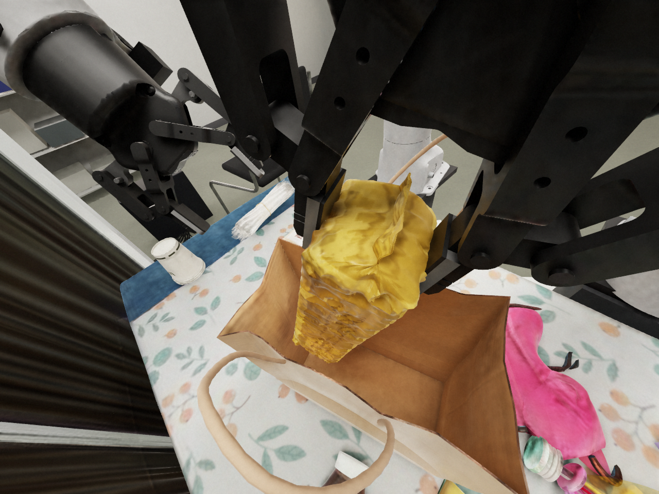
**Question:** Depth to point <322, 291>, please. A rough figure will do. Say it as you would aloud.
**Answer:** ten centimetres

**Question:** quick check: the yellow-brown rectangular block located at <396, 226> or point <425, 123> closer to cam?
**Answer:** point <425, 123>

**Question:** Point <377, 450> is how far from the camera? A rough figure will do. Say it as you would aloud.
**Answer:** thirty-one centimetres

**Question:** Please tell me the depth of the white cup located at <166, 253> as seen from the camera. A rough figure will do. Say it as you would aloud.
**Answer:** forty-nine centimetres

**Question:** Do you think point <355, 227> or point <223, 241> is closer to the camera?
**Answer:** point <355, 227>

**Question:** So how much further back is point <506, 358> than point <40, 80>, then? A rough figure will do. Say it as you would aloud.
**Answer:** seventeen centimetres

